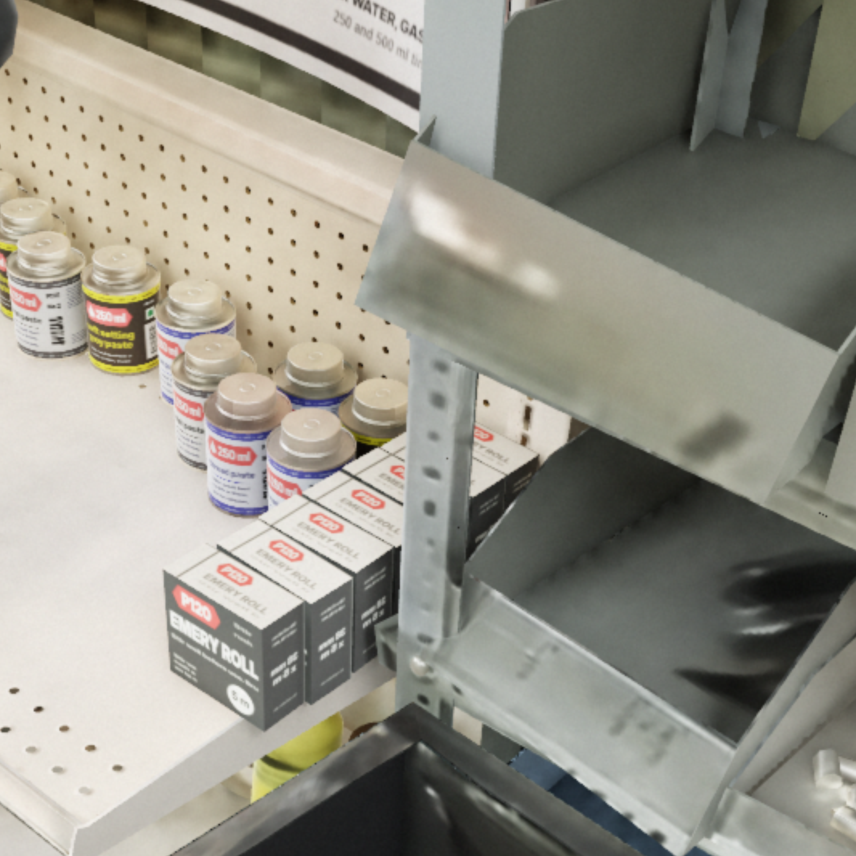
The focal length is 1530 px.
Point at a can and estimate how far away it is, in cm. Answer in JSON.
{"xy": [44, 310], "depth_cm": 129.3}
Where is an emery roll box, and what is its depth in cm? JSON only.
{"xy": [209, 615], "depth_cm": 96.7}
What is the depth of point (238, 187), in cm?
121.3
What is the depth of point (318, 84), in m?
1.357
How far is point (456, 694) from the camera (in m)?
0.992
